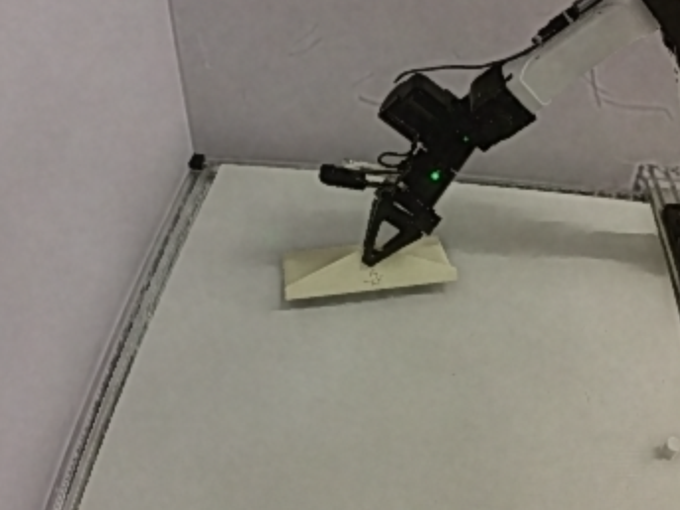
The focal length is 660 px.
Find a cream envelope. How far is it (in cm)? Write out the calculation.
Position in the image: (344, 261)
Opposite edges: (284, 276), (446, 258)
Size in pixels = √((446 − 284)² + (276 − 258)²) = 163 px
Actual size ≈ 21.7 cm
Depth = focal length × actual size / size in pixels = 660 × 21.7 / 163 = 87.9 cm
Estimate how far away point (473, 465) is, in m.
0.68
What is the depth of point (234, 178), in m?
1.02
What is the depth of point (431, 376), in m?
0.76
